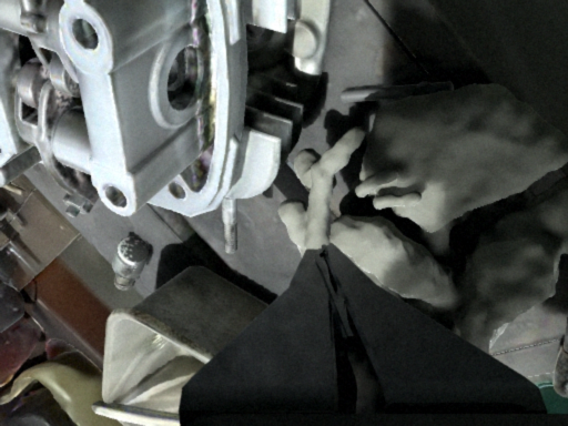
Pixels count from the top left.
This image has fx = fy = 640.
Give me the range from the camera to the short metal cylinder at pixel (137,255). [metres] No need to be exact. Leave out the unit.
0.38
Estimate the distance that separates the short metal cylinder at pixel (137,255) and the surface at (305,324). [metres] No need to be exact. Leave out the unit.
0.29
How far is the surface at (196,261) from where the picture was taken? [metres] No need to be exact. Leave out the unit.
0.38
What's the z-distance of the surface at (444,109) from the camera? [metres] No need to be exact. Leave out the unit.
0.22
